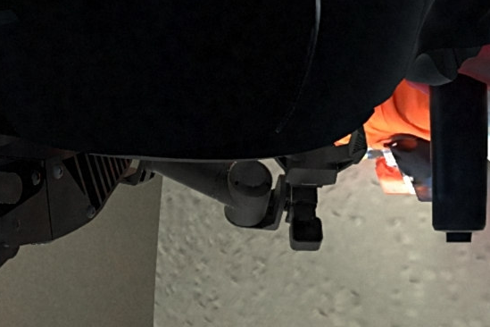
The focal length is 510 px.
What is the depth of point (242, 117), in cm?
13.2
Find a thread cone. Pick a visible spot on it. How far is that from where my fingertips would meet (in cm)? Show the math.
Where the fingertips would meet: at (112, 72), depth ≈ 17.9 cm
Thread cone: at (468, 158), depth ≈ 62.8 cm
Forward = object depth − fingertip depth = 62.8 − 17.9 = 44.9 cm
Right of the fingertips ≈ 26.8 cm
Down from the fingertips ≈ 7.3 cm
Total distance = √(forward² + right² + down²) = √(44.9² + 26.8² + 7.3²) = 52.8 cm
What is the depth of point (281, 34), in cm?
13.4
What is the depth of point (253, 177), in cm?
83.6
